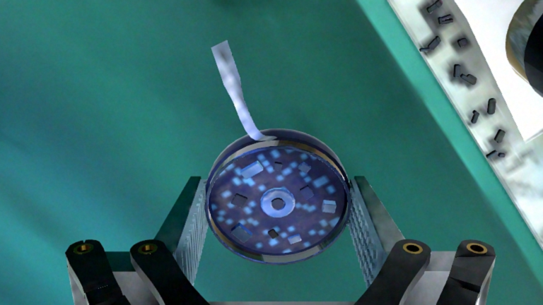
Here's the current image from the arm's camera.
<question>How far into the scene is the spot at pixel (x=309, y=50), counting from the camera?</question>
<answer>10.5in</answer>
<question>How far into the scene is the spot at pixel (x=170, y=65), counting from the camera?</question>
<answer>10.7in</answer>
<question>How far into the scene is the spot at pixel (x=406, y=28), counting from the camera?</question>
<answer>9.9in</answer>
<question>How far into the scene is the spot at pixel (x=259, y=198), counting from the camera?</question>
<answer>8.2in</answer>
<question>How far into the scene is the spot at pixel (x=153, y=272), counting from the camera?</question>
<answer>5.3in</answer>
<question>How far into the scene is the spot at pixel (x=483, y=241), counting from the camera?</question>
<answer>13.1in</answer>
